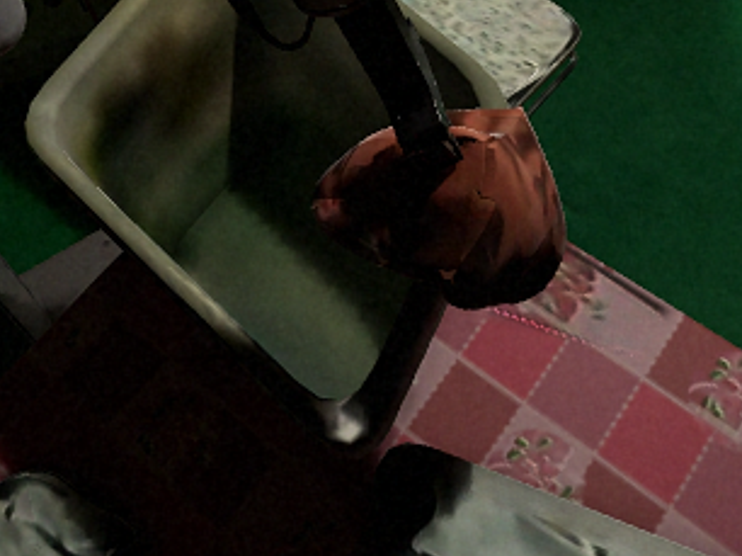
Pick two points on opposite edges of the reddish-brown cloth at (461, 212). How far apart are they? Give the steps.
True size ≈ 14.3 cm
Edge pixels: (340, 244), (557, 188)
Apparent size = √((557 - 340)² + (244 - 188)²) = 224 px
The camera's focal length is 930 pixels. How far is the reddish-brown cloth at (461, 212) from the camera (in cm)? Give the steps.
Distance = focal length × true size / apparent size = 930 × 14.3 / 224 = 59.4 cm
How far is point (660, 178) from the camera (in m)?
1.825
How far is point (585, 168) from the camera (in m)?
1.853
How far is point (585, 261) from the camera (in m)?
0.911
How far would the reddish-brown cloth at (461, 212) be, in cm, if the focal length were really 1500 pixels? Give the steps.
Distance = focal length × true size / apparent size = 1500 × 14.3 / 224 = 95.8 cm
